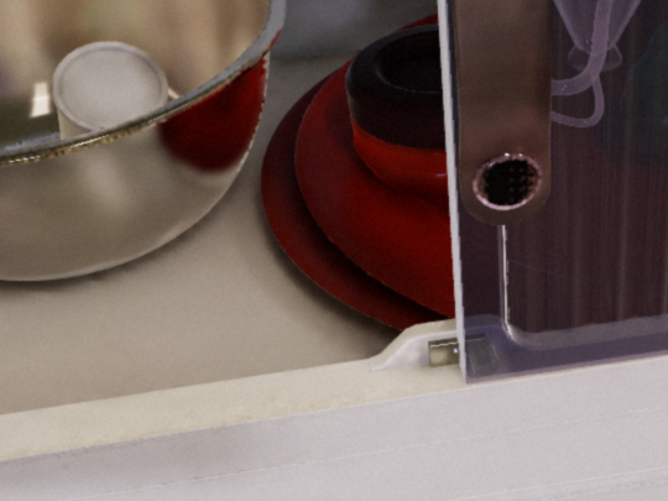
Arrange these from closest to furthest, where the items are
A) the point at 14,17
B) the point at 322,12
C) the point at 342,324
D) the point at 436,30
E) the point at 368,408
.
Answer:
the point at 368,408
the point at 342,324
the point at 436,30
the point at 14,17
the point at 322,12

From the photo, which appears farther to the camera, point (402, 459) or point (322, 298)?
point (322, 298)

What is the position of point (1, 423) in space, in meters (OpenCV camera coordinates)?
(-0.087, 0.045, 0.296)

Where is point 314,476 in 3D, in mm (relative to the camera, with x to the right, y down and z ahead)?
(-5, 60, 302)

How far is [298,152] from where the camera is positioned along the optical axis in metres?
0.43

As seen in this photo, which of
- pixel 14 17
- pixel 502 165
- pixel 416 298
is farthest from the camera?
pixel 14 17

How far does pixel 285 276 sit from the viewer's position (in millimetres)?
398

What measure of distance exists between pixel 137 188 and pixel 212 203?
0.05 meters

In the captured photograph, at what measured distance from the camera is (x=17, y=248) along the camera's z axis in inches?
14.53

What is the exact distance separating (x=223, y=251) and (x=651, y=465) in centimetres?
17.2

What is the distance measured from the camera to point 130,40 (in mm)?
492

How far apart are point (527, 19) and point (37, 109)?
322 mm

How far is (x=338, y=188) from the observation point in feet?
1.33

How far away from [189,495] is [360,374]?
0.183 feet

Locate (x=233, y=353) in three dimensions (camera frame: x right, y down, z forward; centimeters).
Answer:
(-3.3, 3.3, 36.7)

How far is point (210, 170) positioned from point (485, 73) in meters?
0.18

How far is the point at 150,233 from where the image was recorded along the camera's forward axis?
387 mm

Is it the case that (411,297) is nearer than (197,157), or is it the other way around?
(411,297)

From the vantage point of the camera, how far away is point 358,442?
29.7 centimetres

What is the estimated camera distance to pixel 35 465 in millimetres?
288

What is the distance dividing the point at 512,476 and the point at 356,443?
0.154 feet

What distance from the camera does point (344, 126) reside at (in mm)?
442

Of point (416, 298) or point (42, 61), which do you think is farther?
point (42, 61)
